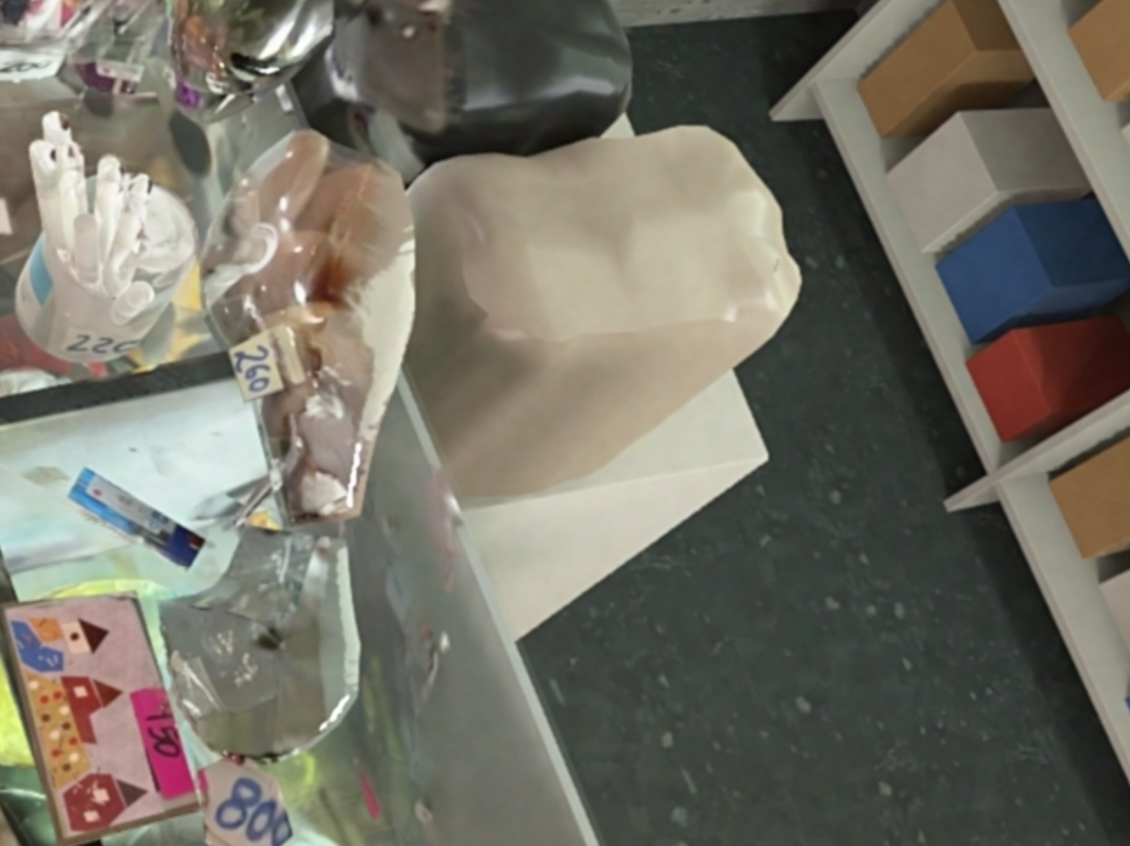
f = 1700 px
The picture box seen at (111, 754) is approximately 75 mm in width.
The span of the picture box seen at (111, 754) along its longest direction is 125 mm.
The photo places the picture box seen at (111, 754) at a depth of 859 mm.
